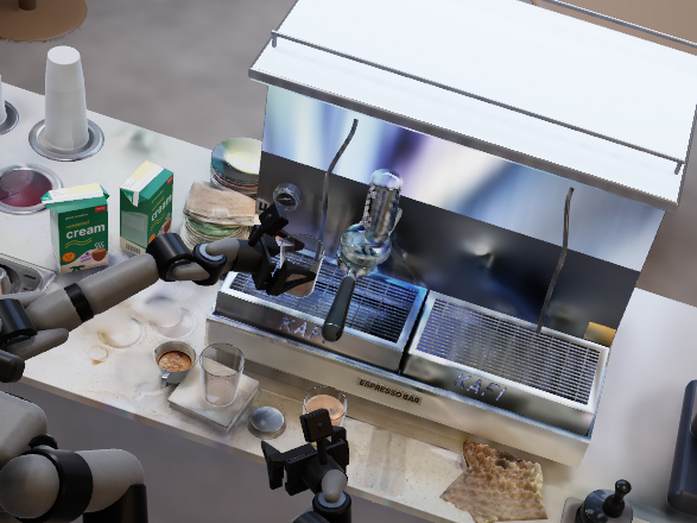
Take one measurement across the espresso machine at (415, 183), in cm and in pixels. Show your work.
True size ≈ 69.5 cm
Edges: (262, 133), (646, 259)
Apparent size = √((646 - 262)² + (259 - 133)²) = 404 px
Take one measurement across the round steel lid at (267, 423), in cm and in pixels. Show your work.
True size ≈ 6.9 cm
Edges: (246, 423), (286, 423)
Apparent size = 286 - 246 = 40 px
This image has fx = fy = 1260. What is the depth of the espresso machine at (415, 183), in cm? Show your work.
Depth = focal length · true size / apparent size = 1260 · 69.5 / 404 = 216.8 cm
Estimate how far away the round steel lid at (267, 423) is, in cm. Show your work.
Depth = focal length · true size / apparent size = 1260 · 6.9 / 40 = 217.3 cm
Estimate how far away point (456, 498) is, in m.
2.189
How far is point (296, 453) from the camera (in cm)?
193.5
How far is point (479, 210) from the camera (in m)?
2.164
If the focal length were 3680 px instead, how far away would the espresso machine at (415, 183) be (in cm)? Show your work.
Depth = focal length · true size / apparent size = 3680 · 69.5 / 404 = 633.1 cm
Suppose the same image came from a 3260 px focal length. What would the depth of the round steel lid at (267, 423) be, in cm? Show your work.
Depth = focal length · true size / apparent size = 3260 · 6.9 / 40 = 562.4 cm
